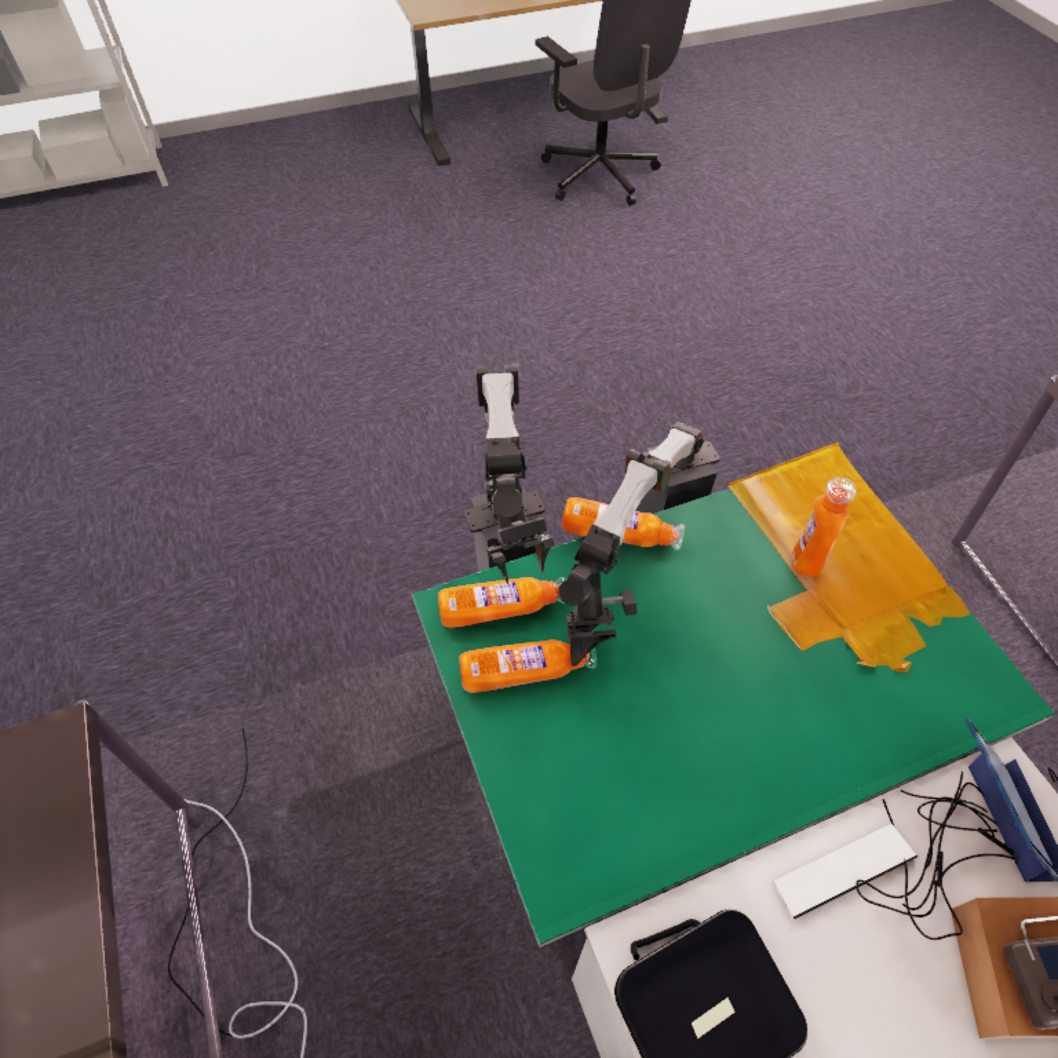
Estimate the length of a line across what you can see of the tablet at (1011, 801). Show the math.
Physical size ≈ 33.1 cm
Edge pixels: (971, 720), (1050, 881)
Size in the image = √((1050 − 971)² + (881 − 720)²) = 179 px
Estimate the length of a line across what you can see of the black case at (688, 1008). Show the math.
Physical size ≈ 27.4 cm
Edge pixels: (630, 1033), (779, 972)
Size in the image = √((779 − 630)² + (1033 − 972)²) = 161 px
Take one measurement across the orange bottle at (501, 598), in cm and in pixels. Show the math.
Physical size ≈ 26.7 cm
Edge pixels: (439, 609), (554, 590)
Size in the image = √((554 − 439)² + (609 − 590)²) = 117 px
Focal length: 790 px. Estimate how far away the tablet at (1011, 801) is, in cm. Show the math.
Depth = focal length × physical size / size in the image = 790 × 33.1 / 179 = 146.1 cm
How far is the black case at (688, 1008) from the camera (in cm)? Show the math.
Depth = focal length × physical size / size in the image = 790 × 27.4 / 161 = 134.4 cm
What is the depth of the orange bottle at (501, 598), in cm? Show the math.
Depth = focal length × physical size / size in the image = 790 × 26.7 / 117 = 180.3 cm
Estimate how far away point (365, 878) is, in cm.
220.3
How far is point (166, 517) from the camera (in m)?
2.928
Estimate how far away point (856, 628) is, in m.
1.819
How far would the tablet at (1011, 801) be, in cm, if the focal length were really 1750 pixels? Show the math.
Depth = focal length × physical size / size in the image = 1750 × 33.1 / 179 = 323.6 cm
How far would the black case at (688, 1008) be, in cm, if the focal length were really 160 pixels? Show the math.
Depth = focal length × physical size / size in the image = 160 × 27.4 / 161 = 27.2 cm
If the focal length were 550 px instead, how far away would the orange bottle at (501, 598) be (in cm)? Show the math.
Depth = focal length × physical size / size in the image = 550 × 26.7 / 117 = 125.5 cm
